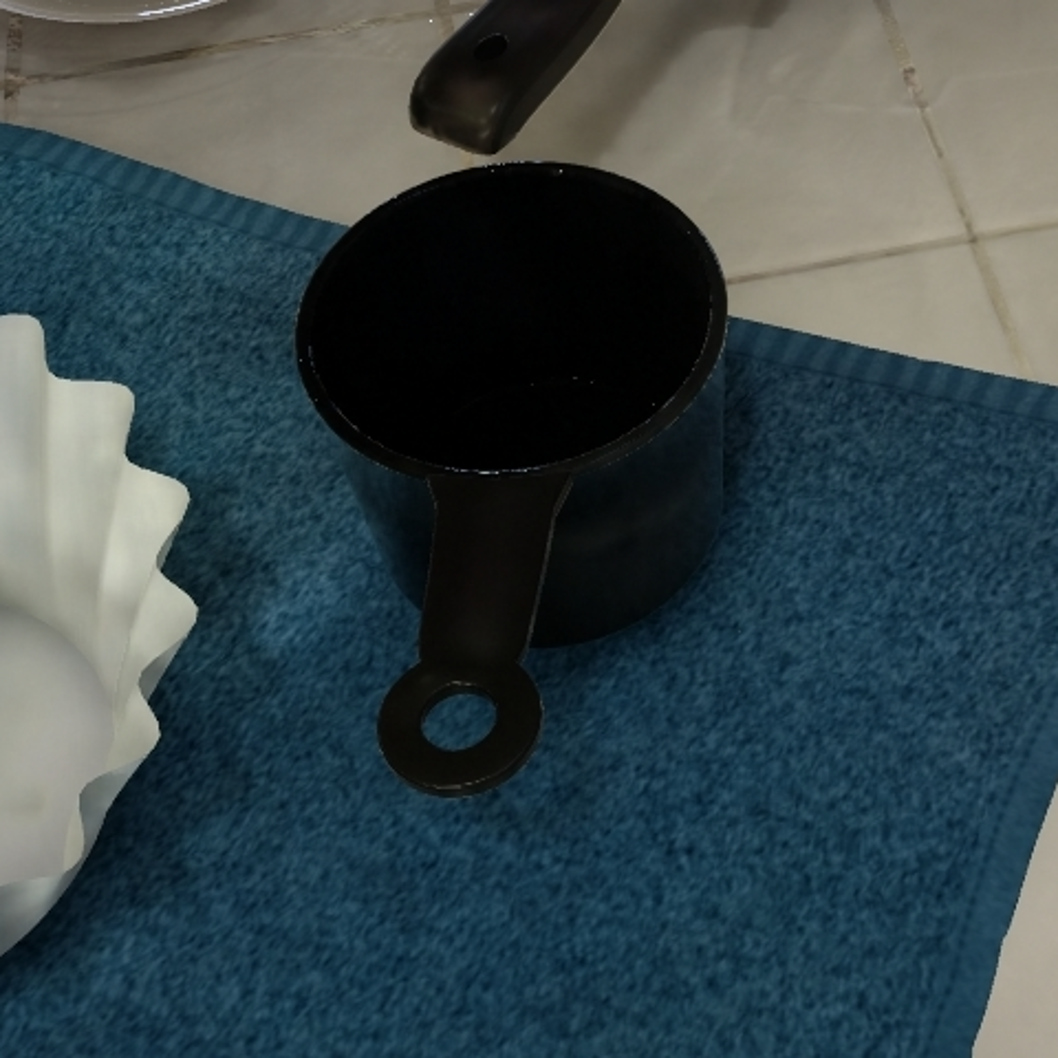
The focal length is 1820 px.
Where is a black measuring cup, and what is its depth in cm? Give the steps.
Location: (563, 463)
Edge pixels: (359, 506), (722, 427)
Apparent size = sqrt((722 - 359)^2 + (506 - 427)^2) = 371 px
Physical size: about 6.7 cm
Distance = focal length * physical size / apparent size = 1820 * 6.7 / 371 = 32.9 cm
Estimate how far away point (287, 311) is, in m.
0.41
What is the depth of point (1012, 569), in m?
0.36
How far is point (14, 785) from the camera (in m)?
0.34
